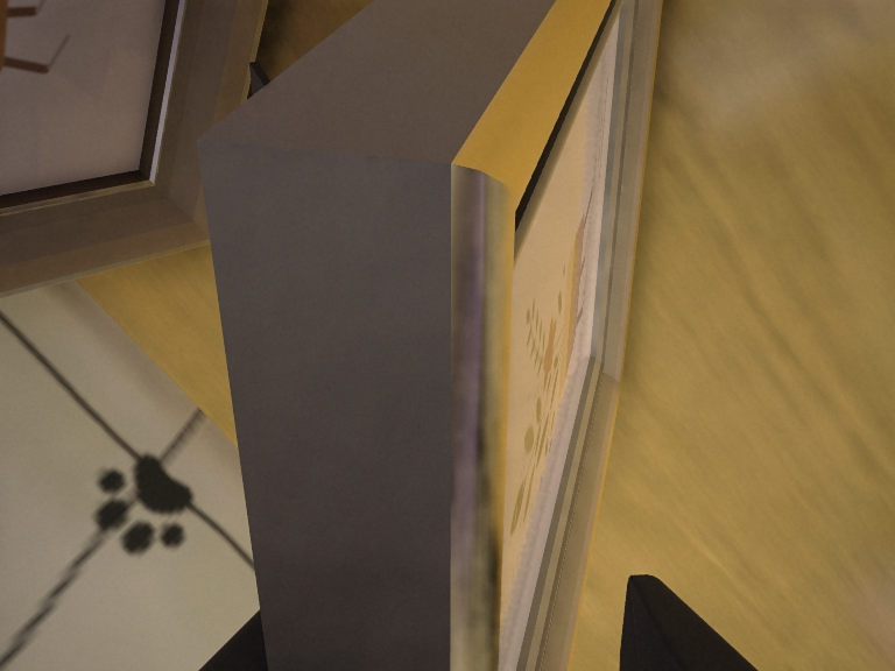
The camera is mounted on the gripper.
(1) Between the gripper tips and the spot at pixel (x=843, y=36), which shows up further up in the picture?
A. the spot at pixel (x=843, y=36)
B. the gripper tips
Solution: A
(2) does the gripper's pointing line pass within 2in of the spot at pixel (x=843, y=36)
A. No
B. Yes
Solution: A
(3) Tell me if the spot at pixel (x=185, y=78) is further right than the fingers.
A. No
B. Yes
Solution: A
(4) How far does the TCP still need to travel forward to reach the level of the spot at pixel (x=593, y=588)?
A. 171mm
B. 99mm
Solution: A
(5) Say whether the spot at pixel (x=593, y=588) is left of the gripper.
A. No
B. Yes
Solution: A
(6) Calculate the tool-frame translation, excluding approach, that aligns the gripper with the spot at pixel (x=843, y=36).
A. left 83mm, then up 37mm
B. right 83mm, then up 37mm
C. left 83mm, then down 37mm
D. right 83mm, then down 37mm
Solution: B
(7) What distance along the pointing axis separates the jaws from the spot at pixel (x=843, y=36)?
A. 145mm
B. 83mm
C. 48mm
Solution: A
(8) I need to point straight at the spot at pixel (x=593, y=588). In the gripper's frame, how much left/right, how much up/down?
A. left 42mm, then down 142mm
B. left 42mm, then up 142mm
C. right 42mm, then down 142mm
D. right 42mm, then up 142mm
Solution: C
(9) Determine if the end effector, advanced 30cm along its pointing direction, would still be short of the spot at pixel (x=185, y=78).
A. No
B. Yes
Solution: A
